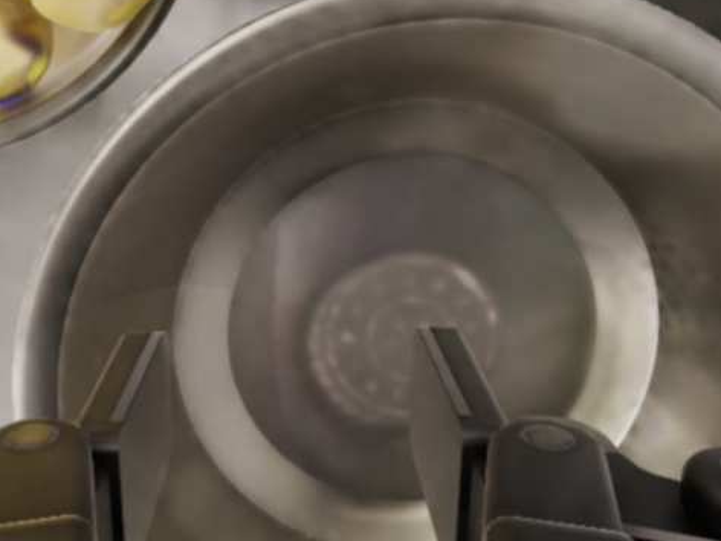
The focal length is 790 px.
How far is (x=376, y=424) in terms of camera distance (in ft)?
0.961

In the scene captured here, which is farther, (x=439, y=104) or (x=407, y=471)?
(x=407, y=471)

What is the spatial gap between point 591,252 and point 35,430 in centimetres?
22.8

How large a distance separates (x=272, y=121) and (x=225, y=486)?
0.439 ft

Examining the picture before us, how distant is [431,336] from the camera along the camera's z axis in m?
0.121

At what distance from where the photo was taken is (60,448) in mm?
79

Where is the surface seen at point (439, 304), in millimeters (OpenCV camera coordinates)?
(27, 12, 282)

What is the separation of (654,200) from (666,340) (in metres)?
0.052

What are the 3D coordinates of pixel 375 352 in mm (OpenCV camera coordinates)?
(5, 29, 285)

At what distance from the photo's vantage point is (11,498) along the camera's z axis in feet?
0.228

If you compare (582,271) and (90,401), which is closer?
(90,401)

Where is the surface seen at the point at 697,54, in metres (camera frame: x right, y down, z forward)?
(0.080, -0.052, 0.197)

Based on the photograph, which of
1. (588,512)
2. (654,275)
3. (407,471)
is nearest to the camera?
(588,512)

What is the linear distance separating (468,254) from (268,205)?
0.071m

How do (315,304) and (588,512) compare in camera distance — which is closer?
(588,512)

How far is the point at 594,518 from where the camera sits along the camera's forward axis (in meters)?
0.071

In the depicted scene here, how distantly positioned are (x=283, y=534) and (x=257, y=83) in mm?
170

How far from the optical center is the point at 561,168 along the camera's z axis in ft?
0.871

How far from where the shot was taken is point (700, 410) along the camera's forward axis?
0.270 metres

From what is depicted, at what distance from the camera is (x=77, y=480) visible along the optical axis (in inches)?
2.88

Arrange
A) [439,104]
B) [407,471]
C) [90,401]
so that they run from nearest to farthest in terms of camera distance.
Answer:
[90,401] < [439,104] < [407,471]

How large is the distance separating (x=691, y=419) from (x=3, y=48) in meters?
0.242

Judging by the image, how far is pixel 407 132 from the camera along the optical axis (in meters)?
0.260
